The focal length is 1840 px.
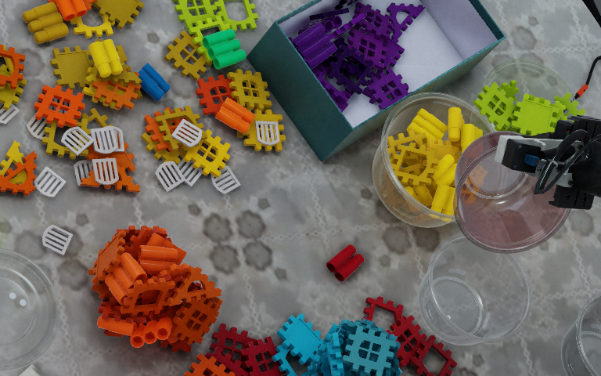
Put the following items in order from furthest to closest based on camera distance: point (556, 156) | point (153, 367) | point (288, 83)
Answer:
point (288, 83)
point (153, 367)
point (556, 156)

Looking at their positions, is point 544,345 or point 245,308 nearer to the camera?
point 245,308

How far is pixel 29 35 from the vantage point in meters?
2.213

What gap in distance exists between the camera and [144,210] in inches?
85.88

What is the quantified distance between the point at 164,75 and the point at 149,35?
0.184 feet

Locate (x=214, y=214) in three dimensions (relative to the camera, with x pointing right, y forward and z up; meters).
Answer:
(-0.104, 2.216, -0.032)

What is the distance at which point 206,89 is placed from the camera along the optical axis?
2270mm

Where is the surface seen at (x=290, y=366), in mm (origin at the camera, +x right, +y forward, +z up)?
(-11, 2156, -210)

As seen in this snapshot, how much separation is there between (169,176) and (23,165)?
0.591 ft

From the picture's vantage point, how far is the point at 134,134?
221.6 centimetres

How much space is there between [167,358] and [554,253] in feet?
1.853

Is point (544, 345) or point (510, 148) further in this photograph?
point (544, 345)

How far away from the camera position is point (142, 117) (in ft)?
7.314

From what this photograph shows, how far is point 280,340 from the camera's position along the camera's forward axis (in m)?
2.184

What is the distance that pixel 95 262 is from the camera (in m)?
2.085

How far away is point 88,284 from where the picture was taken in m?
2.116

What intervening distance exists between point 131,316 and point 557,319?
601 mm
